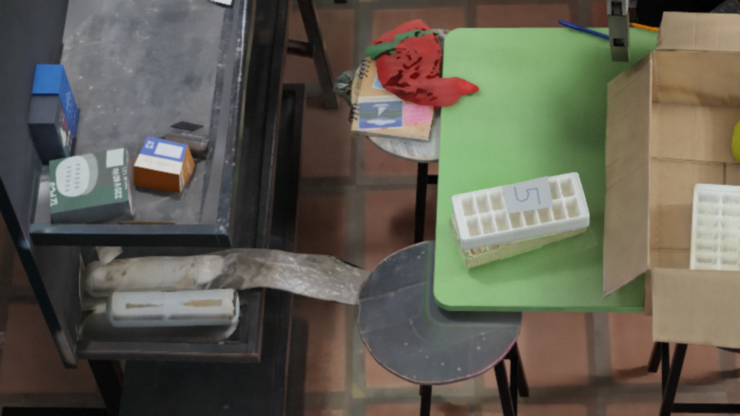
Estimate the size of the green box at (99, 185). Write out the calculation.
True size ≈ 14.6 cm
Opposite edges: (50, 195), (131, 180)
Size in pixels = sqrt((131 - 50)^2 + (195 - 180)^2) = 82 px
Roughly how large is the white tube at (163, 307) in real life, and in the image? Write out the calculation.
True size ≈ 25.4 cm
Opposite edges: (106, 309), (238, 306)
Size in pixels = sqrt((238 - 106)^2 + (309 - 306)^2) = 132 px
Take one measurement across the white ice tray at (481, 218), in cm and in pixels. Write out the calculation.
True size ≈ 9.7 cm
Opposite edges: (455, 219), (506, 209)
Size in pixels = sqrt((506 - 455)^2 + (219 - 209)^2) = 52 px
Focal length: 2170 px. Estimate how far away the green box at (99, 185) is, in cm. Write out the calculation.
Depth = focal length * true size / size in pixels = 2170 * 14.6 / 82 = 386.4 cm
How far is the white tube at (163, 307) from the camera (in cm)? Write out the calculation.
Depth = focal length * true size / size in pixels = 2170 * 25.4 / 132 = 417.6 cm
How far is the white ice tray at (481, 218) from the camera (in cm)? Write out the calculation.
Depth = focal length * true size / size in pixels = 2170 * 9.7 / 52 = 404.8 cm
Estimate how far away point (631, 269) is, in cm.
393.8
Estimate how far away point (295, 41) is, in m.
4.989
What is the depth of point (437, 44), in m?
4.413
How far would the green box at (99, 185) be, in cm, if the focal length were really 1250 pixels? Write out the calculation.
Depth = focal length * true size / size in pixels = 1250 * 14.6 / 82 = 222.6 cm
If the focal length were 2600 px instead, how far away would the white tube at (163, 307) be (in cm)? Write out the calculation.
Depth = focal length * true size / size in pixels = 2600 * 25.4 / 132 = 500.3 cm
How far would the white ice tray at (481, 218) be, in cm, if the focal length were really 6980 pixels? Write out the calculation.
Depth = focal length * true size / size in pixels = 6980 * 9.7 / 52 = 1302.0 cm
